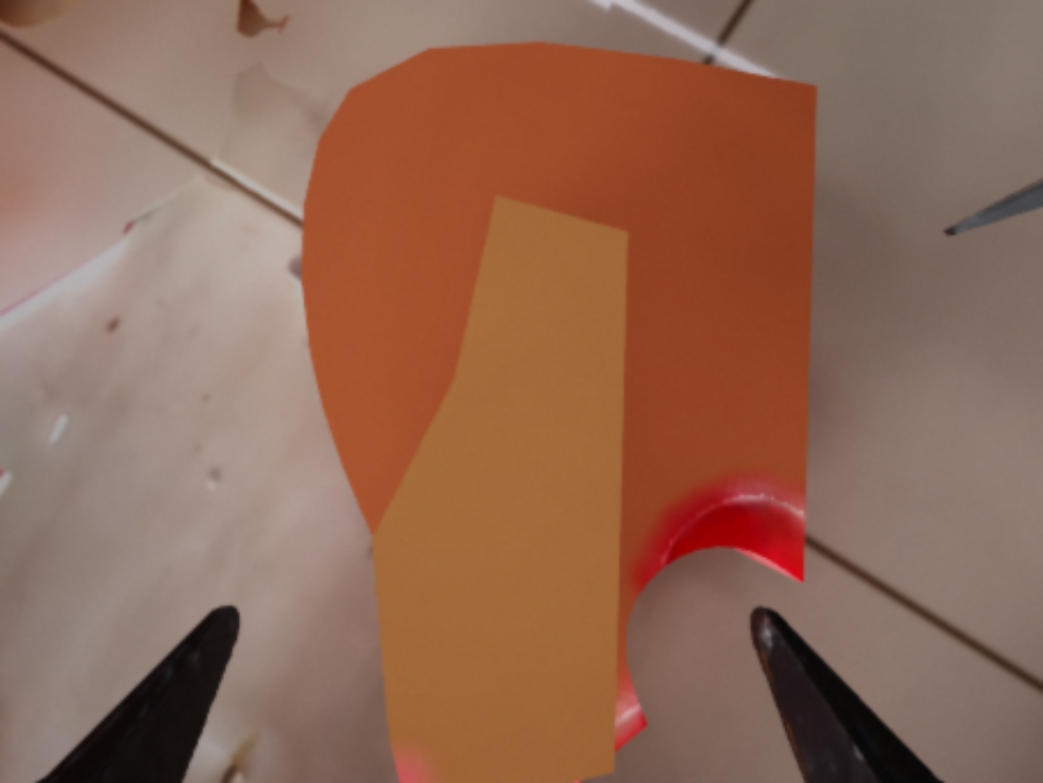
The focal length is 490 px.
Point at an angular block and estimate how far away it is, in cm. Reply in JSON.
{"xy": [533, 641], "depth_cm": 12.1}
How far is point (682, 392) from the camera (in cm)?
17.1
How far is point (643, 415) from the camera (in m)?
0.171
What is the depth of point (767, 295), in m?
0.173
